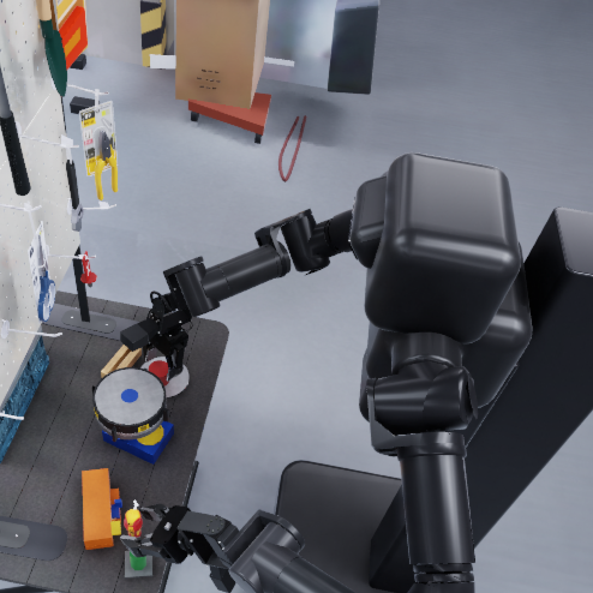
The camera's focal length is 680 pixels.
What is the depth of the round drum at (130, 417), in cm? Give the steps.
Real size ≈ 14.5 cm
Endpoints: (98, 424), (167, 409)
Size in the image = √((167 - 98)² + (424 - 409)²) = 71 px
Depth = focal length × real size / size in the image = 680 × 14.5 / 71 = 138.9 cm
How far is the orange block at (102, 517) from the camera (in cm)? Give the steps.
Real size ≈ 16.0 cm
Endpoints: (101, 469), (103, 547)
Size in the image = √((103 - 101)² + (547 - 469)²) = 78 px
Depth = focal length × real size / size in the image = 680 × 16.0 / 78 = 139.5 cm
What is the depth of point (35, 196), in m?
1.22
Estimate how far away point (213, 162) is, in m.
3.35
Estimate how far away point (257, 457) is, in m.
2.31
